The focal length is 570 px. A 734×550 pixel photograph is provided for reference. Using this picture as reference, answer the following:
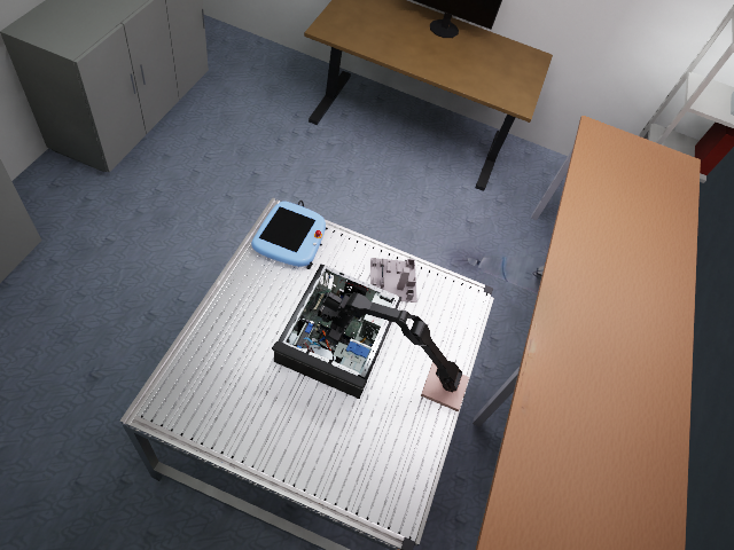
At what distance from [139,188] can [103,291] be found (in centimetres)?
77.1

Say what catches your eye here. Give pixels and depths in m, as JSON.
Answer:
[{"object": "grey parts holder", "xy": [400, 281], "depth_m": 2.469}, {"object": "pendant", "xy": [298, 246], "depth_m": 2.521}]

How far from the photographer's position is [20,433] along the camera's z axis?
2.676m

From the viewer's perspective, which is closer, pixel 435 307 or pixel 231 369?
pixel 231 369

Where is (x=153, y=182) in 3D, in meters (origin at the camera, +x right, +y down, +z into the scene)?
(-1.360, -0.587, 3.630)

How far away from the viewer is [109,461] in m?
2.671

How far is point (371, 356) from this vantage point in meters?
2.136

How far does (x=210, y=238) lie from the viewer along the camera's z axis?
346.0 centimetres

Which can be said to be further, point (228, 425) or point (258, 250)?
point (258, 250)

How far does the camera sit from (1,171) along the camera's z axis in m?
2.733

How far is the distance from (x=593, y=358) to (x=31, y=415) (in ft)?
8.632

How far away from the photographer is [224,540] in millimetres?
2564

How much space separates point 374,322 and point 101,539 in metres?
1.552

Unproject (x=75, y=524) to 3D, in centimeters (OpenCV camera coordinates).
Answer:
(-128.1, 109.5, 250.6)

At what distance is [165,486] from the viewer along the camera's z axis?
2.649 metres

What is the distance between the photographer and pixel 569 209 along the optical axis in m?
3.024

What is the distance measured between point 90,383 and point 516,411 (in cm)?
206.7

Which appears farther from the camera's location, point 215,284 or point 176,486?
point 176,486
